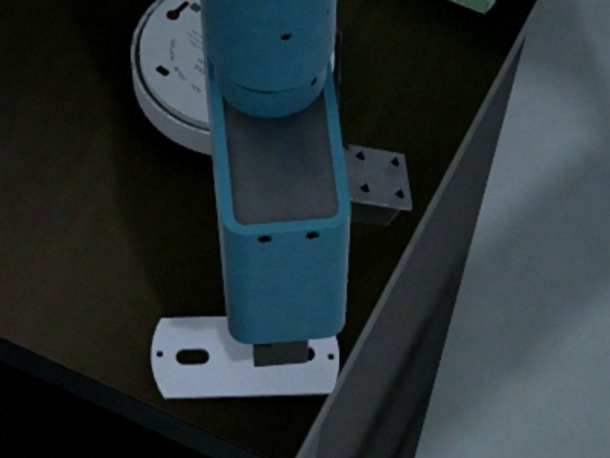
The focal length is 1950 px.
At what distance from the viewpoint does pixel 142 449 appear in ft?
3.861

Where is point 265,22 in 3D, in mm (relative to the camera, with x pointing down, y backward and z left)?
(-71, -675, 14)

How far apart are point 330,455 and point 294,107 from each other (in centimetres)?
37.2

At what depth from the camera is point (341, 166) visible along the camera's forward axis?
2.351ft

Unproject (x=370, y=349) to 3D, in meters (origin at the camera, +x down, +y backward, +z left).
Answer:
(0.063, -1.032, -0.034)

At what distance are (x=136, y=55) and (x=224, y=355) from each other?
0.164 m

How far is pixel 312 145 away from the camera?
72.2 centimetres

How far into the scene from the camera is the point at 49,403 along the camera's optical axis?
1189 mm

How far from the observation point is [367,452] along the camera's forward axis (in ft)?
4.016

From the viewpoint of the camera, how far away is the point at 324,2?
2.236 feet

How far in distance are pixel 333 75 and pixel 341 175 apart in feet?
0.231

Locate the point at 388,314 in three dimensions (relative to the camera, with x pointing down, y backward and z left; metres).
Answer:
(0.045, -1.044, -0.045)

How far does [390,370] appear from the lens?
3.801ft

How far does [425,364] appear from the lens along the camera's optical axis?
1343mm

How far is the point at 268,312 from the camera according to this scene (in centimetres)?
75.0

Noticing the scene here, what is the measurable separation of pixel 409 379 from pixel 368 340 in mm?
282
